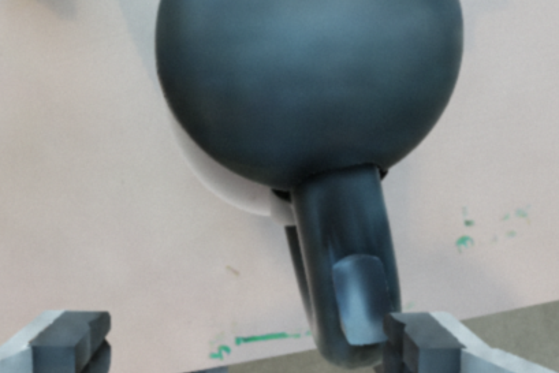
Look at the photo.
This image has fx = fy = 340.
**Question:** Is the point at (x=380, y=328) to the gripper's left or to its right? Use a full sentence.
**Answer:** To grasp the point at (x=380, y=328), the jaws have to slide right.

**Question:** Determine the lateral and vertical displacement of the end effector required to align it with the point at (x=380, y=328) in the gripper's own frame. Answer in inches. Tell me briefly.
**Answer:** Shift 1.7 inches right and 0.5 inches down.

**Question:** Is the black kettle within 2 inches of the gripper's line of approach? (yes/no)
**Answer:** no

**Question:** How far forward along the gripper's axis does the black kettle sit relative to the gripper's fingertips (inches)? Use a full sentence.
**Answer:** Ignoring sideways offset, the black kettle is ahead of the fingertips along the approach axis by 0.9 inches.

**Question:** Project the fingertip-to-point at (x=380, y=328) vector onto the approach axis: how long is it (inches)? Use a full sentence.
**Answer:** The axial distance from the jaws to the point at (x=380, y=328) is 1.0 inches.

